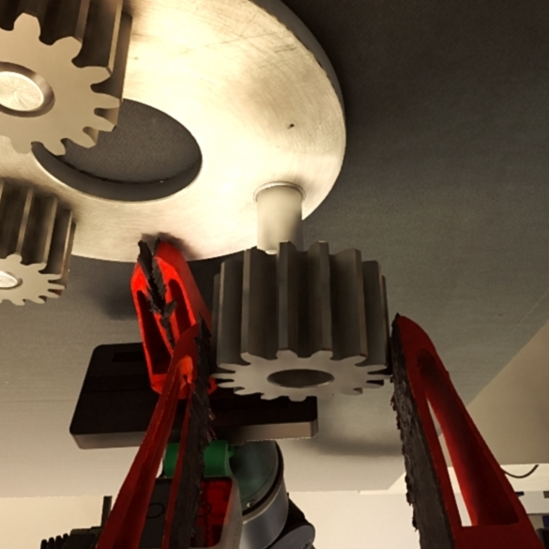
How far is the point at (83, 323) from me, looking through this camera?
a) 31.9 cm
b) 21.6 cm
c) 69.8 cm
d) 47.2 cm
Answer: a
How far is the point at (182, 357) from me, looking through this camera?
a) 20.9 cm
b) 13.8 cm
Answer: b
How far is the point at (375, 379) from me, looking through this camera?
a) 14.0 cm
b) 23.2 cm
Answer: a
